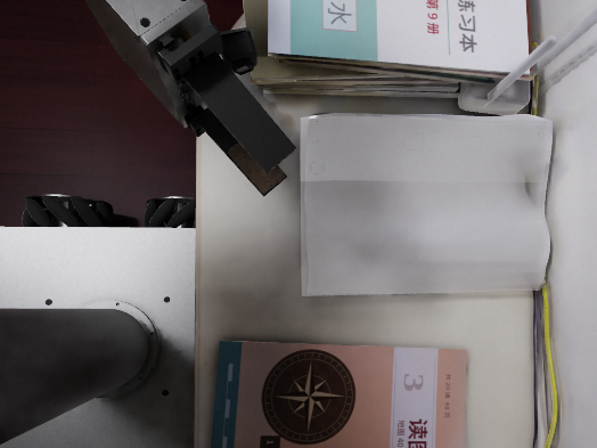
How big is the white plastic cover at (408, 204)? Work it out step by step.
Real span ~ 30.4 cm
Edge pixels: (301, 204), (540, 204)
Apparent span = 540 - 301 = 239 px
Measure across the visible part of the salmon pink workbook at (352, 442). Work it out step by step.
Real span ~ 29.6 cm
Edge pixels: (212, 439), (464, 445)
Apparent span = sqrt((464 - 212)**2 + (445 - 439)**2) = 252 px
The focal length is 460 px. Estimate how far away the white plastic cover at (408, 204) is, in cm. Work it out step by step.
Distance = focal length * real span / apparent span = 460 * 30.4 / 239 = 58.5 cm
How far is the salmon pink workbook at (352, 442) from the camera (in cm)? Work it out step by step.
Distance = focal length * real span / apparent span = 460 * 29.6 / 252 = 54.0 cm
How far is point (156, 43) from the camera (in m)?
0.266
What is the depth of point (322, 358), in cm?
53.8
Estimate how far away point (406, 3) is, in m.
0.510
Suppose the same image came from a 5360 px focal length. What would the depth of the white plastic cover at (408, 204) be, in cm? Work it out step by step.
Distance = focal length * real span / apparent span = 5360 * 30.4 / 239 = 681.8 cm
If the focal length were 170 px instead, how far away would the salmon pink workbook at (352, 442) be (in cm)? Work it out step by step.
Distance = focal length * real span / apparent span = 170 * 29.6 / 252 = 20.0 cm
